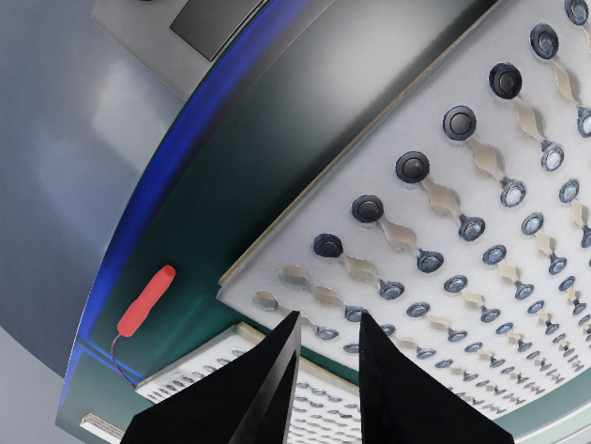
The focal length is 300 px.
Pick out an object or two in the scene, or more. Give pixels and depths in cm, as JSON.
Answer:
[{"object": "white rectangular slab", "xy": [274, 291], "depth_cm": 13.7}, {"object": "small metallic disc", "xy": [584, 116], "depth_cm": 7.2}, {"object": "dark grey disc", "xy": [459, 118], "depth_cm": 8.4}, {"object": "round metallic disc", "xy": [577, 10], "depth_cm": 5.2}]

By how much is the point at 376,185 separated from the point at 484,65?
5.6 cm

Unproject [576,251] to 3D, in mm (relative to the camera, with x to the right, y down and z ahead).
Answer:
(138, 15, 104)

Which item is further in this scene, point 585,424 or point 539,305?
point 585,424

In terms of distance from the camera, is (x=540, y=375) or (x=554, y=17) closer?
(x=554, y=17)

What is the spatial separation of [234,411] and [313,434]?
321 mm

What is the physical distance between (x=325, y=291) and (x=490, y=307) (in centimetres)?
8.7

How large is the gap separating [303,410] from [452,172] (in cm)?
25.1

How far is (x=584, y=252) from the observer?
0.104 meters

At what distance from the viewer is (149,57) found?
25.15 inches

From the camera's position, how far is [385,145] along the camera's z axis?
0.094 meters

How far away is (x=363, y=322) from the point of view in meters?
0.096

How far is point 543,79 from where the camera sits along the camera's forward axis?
2.78 inches

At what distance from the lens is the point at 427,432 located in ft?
0.129

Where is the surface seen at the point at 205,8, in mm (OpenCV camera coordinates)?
(-215, -483, 558)

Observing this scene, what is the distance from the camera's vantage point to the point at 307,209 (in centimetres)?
11.1

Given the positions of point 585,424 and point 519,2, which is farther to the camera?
point 585,424

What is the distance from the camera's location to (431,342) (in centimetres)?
14.9
